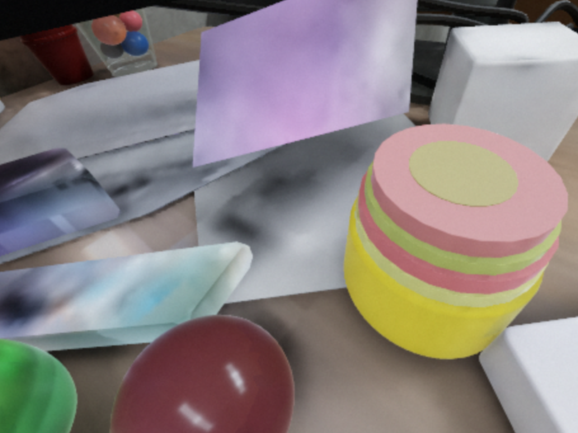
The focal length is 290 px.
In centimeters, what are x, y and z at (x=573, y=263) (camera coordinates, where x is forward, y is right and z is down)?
(14.4, 14.1, 2.3)

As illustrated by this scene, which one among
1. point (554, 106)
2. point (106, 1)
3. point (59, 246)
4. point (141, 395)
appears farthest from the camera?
point (59, 246)

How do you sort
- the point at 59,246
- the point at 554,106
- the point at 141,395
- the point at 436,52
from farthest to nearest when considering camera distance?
the point at 436,52
the point at 59,246
the point at 554,106
the point at 141,395

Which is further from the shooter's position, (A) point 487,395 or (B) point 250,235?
(B) point 250,235

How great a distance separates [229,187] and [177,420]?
0.160m

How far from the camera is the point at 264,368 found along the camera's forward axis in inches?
3.39

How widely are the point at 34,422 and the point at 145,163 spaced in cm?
20.0

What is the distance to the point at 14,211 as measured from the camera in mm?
175

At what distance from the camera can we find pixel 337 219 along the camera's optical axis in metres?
0.180

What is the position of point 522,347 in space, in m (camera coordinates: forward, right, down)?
(0.097, 0.078, 0.043)

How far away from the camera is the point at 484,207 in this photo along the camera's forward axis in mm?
84

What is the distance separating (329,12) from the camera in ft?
0.378

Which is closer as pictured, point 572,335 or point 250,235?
point 572,335

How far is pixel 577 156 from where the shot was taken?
0.197 m

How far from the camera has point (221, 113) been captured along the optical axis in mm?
118

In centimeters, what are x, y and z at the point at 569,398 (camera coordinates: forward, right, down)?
(8.6, 8.3, 5.4)

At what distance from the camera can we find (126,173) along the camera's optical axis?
24.1 cm

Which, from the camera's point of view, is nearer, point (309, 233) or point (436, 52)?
point (309, 233)

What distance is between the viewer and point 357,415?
11.1 cm

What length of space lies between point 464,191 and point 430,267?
1.01 inches

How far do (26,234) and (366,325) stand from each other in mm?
218

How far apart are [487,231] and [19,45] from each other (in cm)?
63.5

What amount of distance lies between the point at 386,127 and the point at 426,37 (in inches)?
57.28
